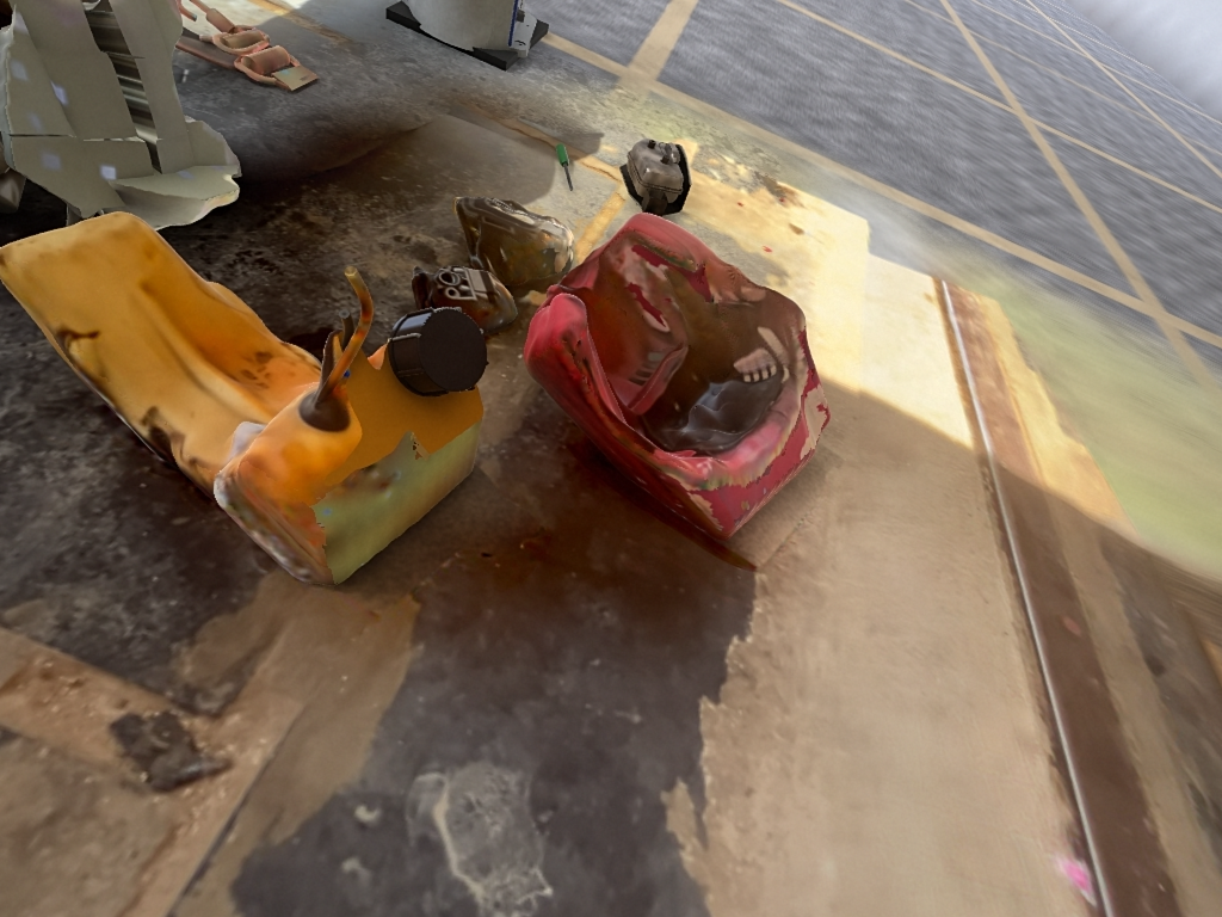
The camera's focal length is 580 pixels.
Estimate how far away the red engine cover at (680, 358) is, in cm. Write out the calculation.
Real size: about 23.3 cm
Opposite edges: (585, 259), (793, 477)
Size in the image = sqrt((793 - 585)^2 + (477 - 259)^2) = 301 px
Depth = focal length * real size / size in the image = 580 * 23.3 / 301 = 44.9 cm
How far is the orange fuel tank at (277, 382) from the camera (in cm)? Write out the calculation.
Real size: about 23.6 cm
Opposite edges: (103, 215), (419, 519)
Size in the image = sqrt((419 - 103)^2 + (519 - 215)^2) = 438 px
Depth = focal length * real size / size in the image = 580 * 23.6 / 438 = 31.3 cm
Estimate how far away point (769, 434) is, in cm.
41.6
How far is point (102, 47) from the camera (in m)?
0.386
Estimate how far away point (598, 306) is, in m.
0.456
